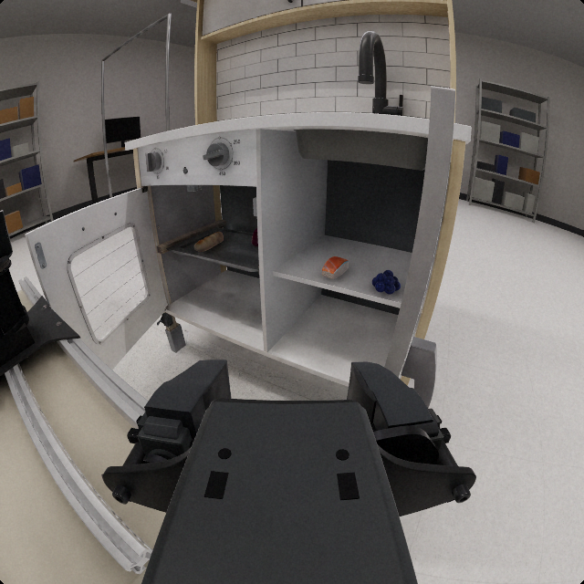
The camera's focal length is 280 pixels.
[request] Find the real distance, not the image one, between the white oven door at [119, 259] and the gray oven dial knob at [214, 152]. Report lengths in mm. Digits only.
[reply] 296
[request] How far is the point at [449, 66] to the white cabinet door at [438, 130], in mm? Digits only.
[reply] 555
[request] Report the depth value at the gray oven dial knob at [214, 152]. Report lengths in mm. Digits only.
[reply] 389
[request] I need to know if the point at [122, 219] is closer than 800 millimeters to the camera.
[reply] Yes
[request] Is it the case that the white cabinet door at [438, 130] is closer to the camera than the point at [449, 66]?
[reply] Yes
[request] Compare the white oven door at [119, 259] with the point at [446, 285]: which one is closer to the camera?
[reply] white oven door at [119, 259]
